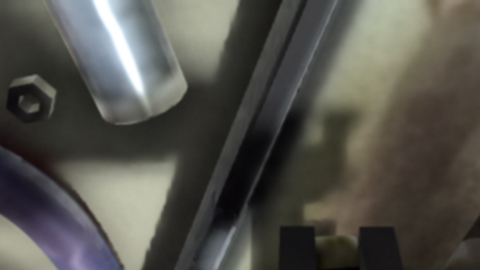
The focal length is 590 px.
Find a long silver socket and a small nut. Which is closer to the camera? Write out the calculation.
Long silver socket: at (119, 59), depth: about 12.2 cm
Small nut: at (41, 110), depth: about 14.2 cm
Compare the depths: 12.2 < 14.2
Closer: long silver socket
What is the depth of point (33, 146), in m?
0.152
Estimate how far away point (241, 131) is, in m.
0.135
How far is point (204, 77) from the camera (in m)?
0.149
